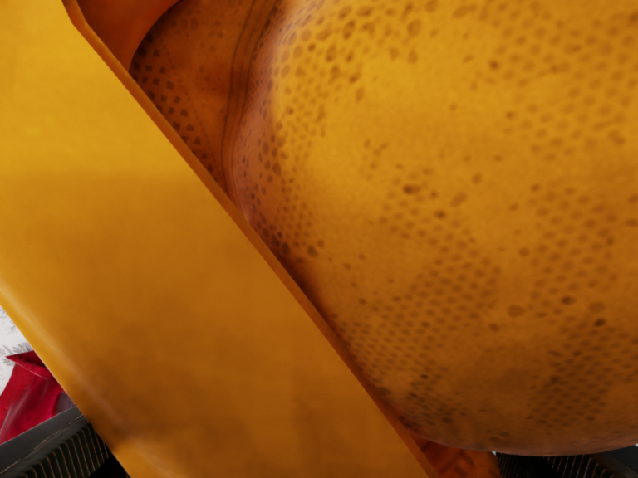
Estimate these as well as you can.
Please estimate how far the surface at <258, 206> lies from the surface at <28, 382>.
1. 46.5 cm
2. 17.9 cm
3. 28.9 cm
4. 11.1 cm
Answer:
1. 46.5 cm
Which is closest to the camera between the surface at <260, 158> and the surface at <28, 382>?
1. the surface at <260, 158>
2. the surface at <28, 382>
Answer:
1. the surface at <260, 158>
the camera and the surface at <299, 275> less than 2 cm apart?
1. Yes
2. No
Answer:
2. No
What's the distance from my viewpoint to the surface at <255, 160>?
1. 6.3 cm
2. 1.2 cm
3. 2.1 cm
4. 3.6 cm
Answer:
1. 6.3 cm
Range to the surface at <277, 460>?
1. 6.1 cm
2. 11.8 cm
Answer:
1. 6.1 cm
